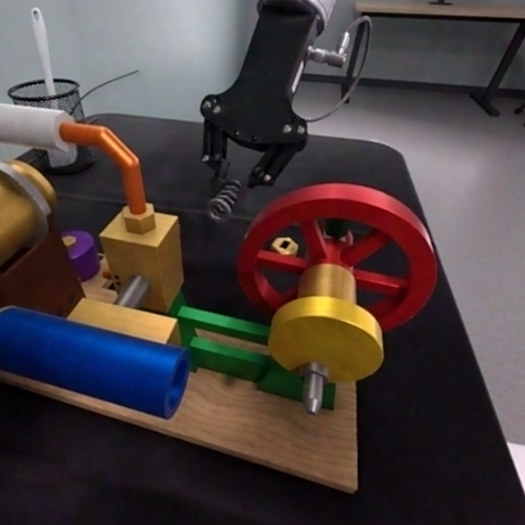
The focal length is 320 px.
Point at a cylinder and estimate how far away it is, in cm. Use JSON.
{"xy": [137, 377], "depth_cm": 12.0}
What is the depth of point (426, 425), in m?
0.219
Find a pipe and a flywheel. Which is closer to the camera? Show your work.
Pipe: at (48, 133), depth ≈ 13.0 cm
Flywheel: at (420, 287), depth ≈ 16.1 cm
Compare the depths: 13.0 < 16.1
Closer: pipe
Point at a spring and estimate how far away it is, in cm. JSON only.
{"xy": [225, 207], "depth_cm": 25.5}
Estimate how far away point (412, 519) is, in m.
0.181
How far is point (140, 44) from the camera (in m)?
1.399
